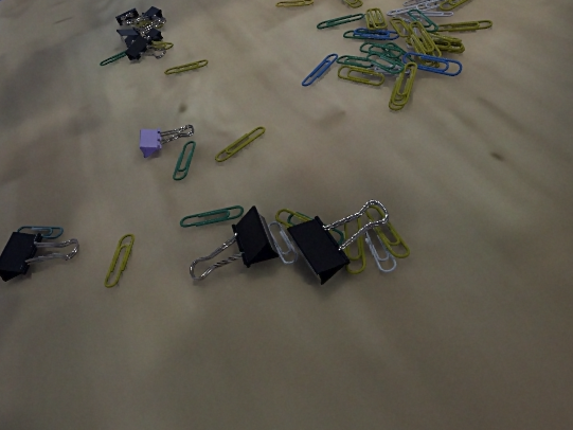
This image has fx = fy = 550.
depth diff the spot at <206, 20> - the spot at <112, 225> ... 6in.
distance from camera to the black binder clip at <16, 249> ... 11in.
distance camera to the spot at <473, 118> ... 10in.
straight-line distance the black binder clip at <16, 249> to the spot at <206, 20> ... 10in.
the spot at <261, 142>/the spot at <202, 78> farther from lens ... The spot at <202, 78>.
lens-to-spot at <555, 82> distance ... 10in.
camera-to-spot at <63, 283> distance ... 11in.
